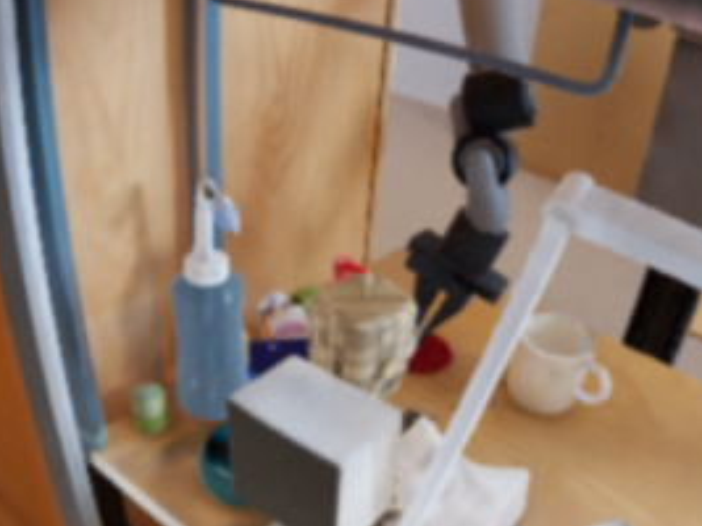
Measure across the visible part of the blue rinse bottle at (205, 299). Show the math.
Real span ≈ 6.7 cm
Opposite edges: (171, 301), (244, 298)
Span in the image = √((244 - 171)² + (301 - 298)²) = 73 px
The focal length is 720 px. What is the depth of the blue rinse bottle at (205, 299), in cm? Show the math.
Depth = focal length · real span / span in the image = 720 · 6.7 / 73 = 66.1 cm
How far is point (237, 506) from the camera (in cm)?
62.5
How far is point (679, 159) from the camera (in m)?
0.903
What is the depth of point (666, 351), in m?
1.172
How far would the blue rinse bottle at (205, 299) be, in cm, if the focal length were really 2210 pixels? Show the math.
Depth = focal length · real span / span in the image = 2210 · 6.7 / 73 = 202.8 cm
